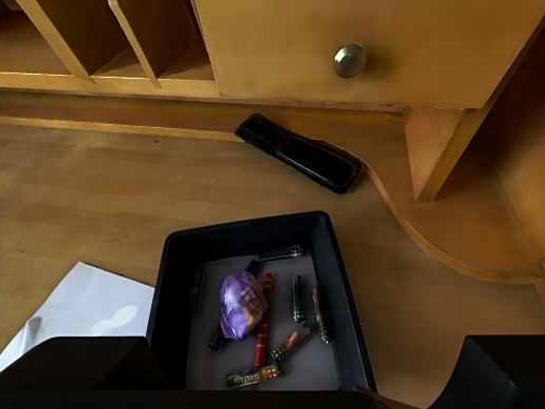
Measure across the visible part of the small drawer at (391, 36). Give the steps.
Real size ≈ 20.4 cm
Opposite edges: (207, 45), (533, 30)
Apparent size = √((533 - 207)² + (45 - 30)²) = 326 px
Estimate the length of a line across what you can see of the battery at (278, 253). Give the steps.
Real size ≈ 4.9 cm
Opposite edges: (258, 256), (302, 250)
Apparent size = √((302 - 258)² + (256 - 250)²) = 44 px
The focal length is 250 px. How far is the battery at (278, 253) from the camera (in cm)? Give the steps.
Depth = focal length · real size / apparent size = 250 · 4.9 / 44 = 27.8 cm
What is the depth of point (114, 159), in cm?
41.0
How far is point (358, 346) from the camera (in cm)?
19.1
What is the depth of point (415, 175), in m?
0.32
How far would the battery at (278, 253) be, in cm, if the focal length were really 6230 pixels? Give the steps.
Depth = focal length · real size / apparent size = 6230 · 4.9 / 44 = 693.8 cm
